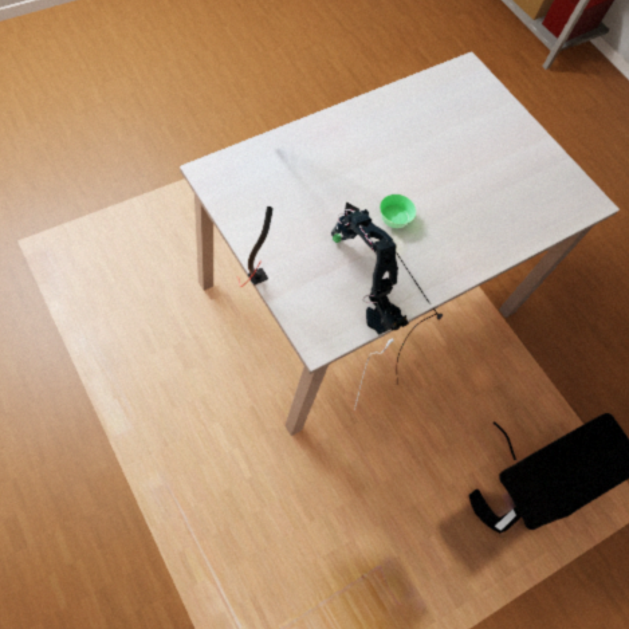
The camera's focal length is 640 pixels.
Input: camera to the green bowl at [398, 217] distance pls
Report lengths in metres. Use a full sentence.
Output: As far as I can tell, the green bowl at [398, 217] is 2.05 meters from the camera.
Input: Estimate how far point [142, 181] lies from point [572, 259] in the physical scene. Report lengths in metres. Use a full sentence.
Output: The direct distance between point [572, 259] and point [142, 181] works out to 1.97 meters.
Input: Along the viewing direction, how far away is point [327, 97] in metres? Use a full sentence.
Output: Relative to the camera, point [327, 97] sits at a depth of 3.26 meters.
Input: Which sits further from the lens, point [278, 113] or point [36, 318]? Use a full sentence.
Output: As for point [36, 318] and point [278, 113], the farther away is point [278, 113].
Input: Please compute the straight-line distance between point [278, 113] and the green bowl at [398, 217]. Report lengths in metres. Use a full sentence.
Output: As the crow flies, point [278, 113] to the green bowl at [398, 217] is 1.39 meters.
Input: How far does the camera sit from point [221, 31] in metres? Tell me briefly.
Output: From the lens, point [221, 31] is about 3.38 meters away.
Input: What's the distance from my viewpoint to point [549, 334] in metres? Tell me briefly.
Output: The z-distance from the camera to point [549, 334] is 2.79 meters.
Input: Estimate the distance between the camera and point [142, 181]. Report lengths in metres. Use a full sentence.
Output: As far as I can tell, point [142, 181] is 2.87 meters from the camera.
